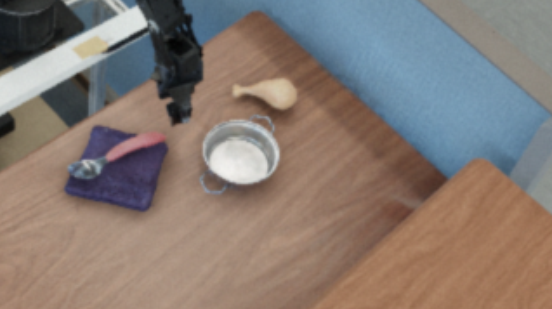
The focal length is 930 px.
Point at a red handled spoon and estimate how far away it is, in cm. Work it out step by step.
Location: (92, 170)
Endpoints: (72, 175), (164, 135)
Size in pixels = √((164 − 72)² + (175 − 135)²) = 100 px
Actual size ≈ 12.8 cm
Depth = focal length × actual size ÷ size in pixels = 930 × 12.8 ÷ 100 = 119.0 cm
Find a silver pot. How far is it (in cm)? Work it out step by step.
Location: (231, 160)
Endpoints: (204, 163), (277, 146)
Size in pixels = √((277 − 204)² + (163 − 146)²) = 75 px
Actual size ≈ 10.0 cm
Depth = focal length × actual size ÷ size in pixels = 930 × 10.0 ÷ 75 = 124.0 cm
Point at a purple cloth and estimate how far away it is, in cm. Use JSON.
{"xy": [129, 170], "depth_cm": 115.7}
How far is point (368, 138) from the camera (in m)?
1.29
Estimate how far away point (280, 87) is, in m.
1.27
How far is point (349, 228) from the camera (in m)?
1.20
